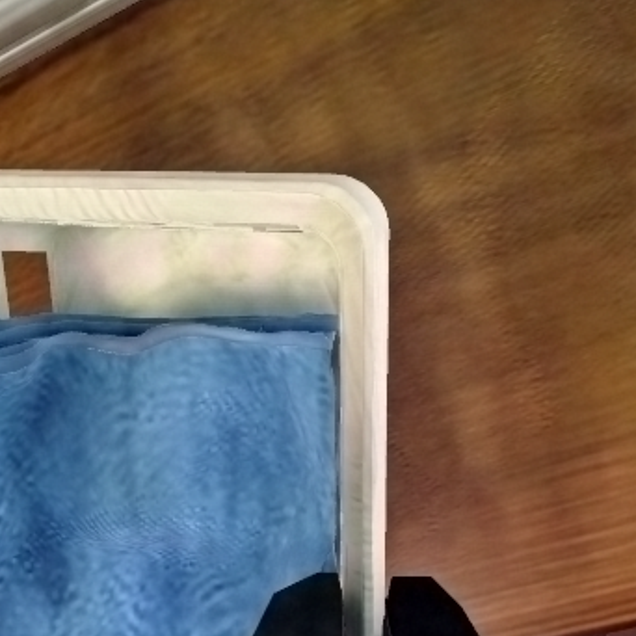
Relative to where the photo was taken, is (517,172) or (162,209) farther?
(517,172)

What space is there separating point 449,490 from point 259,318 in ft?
0.22

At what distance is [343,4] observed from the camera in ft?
0.61

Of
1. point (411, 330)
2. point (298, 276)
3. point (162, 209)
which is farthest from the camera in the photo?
point (411, 330)

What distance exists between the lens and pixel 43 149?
213 mm

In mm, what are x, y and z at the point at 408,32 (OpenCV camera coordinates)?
(18, -56, 185)

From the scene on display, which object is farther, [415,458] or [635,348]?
[415,458]

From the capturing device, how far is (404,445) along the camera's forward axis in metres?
0.21

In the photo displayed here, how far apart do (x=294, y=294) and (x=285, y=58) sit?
50 mm

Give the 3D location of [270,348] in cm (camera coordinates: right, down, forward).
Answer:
(-0.9, 0.6, 17.2)

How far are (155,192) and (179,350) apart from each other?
5.7 centimetres

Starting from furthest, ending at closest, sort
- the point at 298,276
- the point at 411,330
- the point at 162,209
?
the point at 411,330, the point at 298,276, the point at 162,209

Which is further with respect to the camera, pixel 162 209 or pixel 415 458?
pixel 415 458

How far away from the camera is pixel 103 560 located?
0.19 m

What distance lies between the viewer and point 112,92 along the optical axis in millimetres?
204

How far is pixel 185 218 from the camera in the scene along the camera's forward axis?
0.13m

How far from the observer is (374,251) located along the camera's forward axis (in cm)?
11.0

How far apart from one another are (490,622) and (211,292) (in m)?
0.11

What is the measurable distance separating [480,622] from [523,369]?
0.07m

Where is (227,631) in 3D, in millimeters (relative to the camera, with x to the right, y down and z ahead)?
(-19, 65, 193)

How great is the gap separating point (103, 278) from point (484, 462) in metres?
0.09

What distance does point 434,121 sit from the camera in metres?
0.19

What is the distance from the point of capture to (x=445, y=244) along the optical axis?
0.20m
